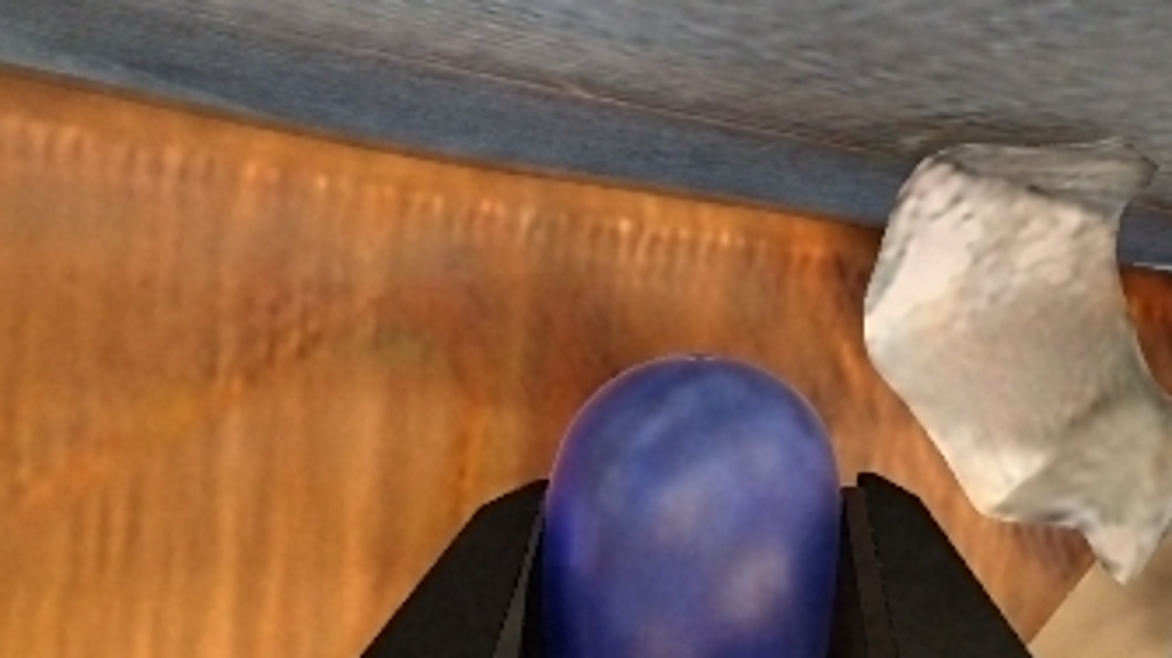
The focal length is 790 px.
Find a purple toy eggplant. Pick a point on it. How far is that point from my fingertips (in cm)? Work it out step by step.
Where the fingertips would meet: at (691, 541), depth ≈ 10.7 cm
Purple toy eggplant: at (697, 652), depth ≈ 8.5 cm
Forward = object depth - fingertip depth = 8.5 - 10.7 = -2.2 cm
Right of the fingertips ≈ 0.1 cm
Down from the fingertips ≈ 0.7 cm
Straight-line distance = √(forward² + right² + down²) = √((-2.2)² + 0.1² + 0.7²) = 2.3 cm
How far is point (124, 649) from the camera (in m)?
0.108
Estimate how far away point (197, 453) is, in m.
0.108
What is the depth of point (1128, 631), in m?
0.150
